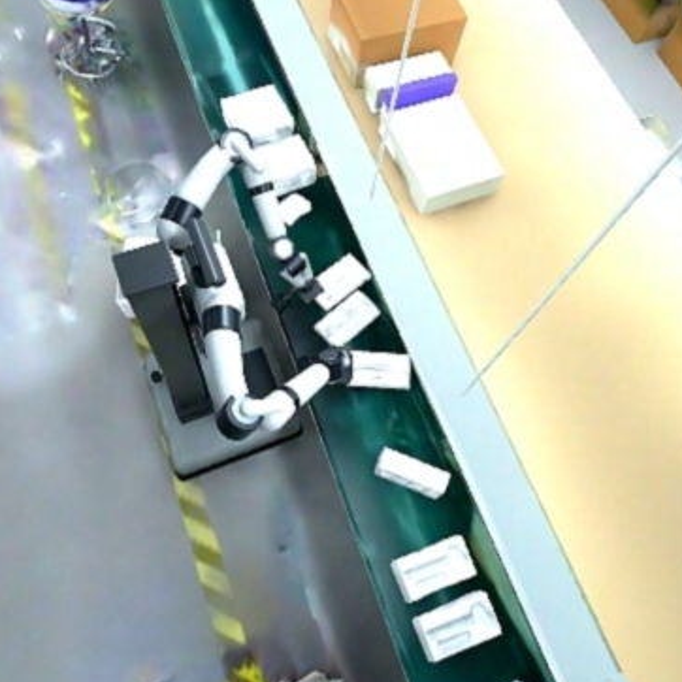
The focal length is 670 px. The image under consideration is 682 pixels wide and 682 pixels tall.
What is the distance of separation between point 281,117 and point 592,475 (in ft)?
4.651

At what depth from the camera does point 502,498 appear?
37.71 inches

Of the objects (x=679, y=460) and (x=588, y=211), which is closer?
(x=679, y=460)

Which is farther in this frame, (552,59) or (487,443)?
(552,59)

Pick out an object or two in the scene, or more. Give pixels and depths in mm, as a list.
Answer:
- white moulded tray (389, 364): 1951 mm
- long white box (470, 168): 1565 mm
- purple block (422, 89): 1602 mm
- stool (81, 10): 2677 mm

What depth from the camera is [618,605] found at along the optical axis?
1.319 m

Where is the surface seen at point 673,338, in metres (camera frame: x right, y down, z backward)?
(0.754, -0.009, -1.537)

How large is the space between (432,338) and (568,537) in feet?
1.936

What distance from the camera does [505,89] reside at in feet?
5.781

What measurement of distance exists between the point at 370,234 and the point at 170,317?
736 millimetres

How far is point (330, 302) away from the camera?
6.554ft

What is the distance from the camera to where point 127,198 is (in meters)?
2.816

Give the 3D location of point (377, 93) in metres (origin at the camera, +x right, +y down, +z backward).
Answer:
(0.090, -0.609, -1.611)

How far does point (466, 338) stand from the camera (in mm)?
1490

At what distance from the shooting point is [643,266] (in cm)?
159.9

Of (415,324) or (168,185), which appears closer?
(415,324)

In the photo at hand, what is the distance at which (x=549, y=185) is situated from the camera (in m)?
1.660

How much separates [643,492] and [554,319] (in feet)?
1.318
